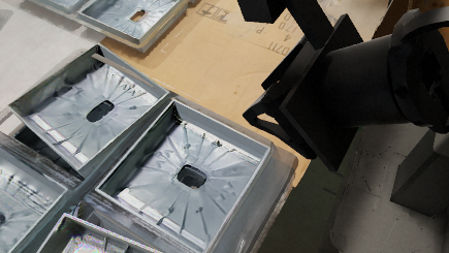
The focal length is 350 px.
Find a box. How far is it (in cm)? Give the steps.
Location: (147, 186)
Edges: (149, 224), (214, 119)
Span in the image = √((214 - 149)² + (224 - 119)²) = 123 px
Real span ≈ 13.4 cm
Distance from the camera = focal length × real span / span in the image = 350 × 13.4 / 123 = 38.1 cm
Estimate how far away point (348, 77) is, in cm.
21.7
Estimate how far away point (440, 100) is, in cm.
21.9
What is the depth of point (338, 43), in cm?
25.6
